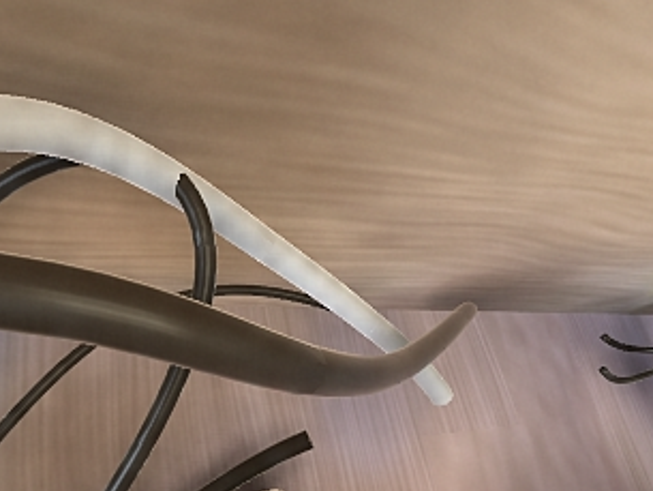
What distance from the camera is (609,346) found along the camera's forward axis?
281 mm

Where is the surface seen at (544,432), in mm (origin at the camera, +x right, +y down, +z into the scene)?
(96, 88, 218)

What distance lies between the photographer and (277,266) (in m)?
0.10

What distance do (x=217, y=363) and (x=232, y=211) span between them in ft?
0.16

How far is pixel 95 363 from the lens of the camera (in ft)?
0.41

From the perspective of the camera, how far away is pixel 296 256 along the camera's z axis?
0.320 feet

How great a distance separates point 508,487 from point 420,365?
5.24 inches

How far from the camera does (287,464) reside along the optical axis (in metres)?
0.14

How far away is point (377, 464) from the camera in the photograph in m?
0.16

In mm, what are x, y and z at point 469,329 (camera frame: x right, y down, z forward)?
(63, 43, 228)

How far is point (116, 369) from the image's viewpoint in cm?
12.8

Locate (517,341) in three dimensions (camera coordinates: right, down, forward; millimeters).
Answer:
(88, 51, 241)

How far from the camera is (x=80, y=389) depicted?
0.12 metres

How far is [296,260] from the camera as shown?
0.10m

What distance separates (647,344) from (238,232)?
0.30 metres
